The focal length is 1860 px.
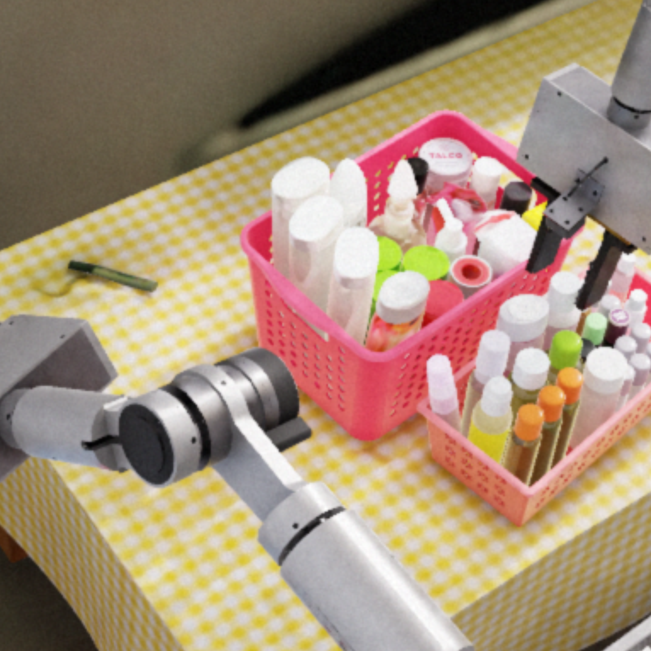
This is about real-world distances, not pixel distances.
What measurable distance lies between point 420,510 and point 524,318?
191 mm

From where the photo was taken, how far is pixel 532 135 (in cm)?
150.5

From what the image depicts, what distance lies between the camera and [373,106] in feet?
6.280

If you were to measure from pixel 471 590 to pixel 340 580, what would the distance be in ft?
2.018

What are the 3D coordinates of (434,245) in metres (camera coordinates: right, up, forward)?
(0.099, 0.072, 1.692)

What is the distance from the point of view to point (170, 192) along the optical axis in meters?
1.817

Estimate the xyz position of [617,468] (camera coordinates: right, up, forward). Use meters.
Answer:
(0.257, -0.126, 1.638)

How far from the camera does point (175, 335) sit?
67.01 inches

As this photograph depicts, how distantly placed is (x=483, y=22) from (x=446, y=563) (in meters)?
0.929

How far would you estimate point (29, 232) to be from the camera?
2067 mm

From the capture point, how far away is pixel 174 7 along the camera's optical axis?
6.412ft

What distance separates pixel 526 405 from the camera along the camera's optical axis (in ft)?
4.965

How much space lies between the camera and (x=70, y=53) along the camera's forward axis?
1.912 meters

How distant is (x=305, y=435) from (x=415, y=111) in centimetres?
93.2

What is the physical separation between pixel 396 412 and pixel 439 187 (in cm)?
21.6

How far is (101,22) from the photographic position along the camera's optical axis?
1907mm

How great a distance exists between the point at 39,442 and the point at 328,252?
0.547m

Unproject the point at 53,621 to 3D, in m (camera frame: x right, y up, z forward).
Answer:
(-0.293, -0.319, 1.987)
